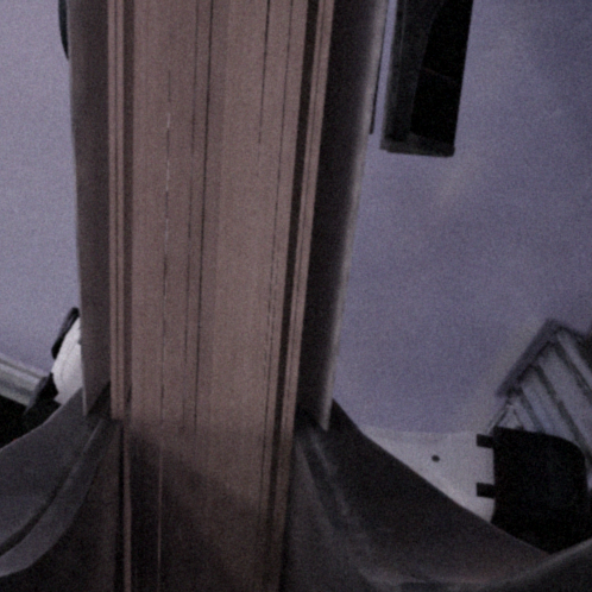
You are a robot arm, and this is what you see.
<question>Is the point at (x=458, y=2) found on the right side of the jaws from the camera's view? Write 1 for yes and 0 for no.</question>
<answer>1</answer>
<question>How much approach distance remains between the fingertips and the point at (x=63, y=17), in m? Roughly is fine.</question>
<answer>0.25</answer>
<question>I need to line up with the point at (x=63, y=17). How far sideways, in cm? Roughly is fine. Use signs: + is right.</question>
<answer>-7</answer>
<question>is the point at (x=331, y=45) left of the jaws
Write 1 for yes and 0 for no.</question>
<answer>0</answer>
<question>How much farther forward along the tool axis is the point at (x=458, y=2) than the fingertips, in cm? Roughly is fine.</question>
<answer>18</answer>
